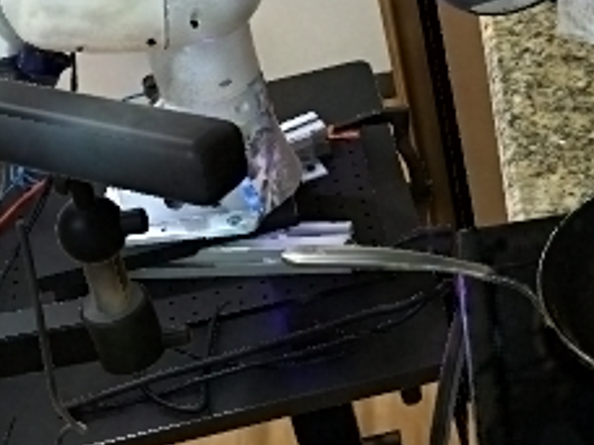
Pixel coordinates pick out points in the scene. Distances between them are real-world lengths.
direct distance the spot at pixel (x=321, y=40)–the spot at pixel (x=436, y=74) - 3.4ft
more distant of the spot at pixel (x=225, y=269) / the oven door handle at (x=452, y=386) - The spot at pixel (x=225, y=269)
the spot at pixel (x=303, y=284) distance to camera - 5.0ft
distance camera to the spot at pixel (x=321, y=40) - 10.4ft
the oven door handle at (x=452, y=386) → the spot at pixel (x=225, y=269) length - 1.3ft
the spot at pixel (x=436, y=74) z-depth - 7.1ft
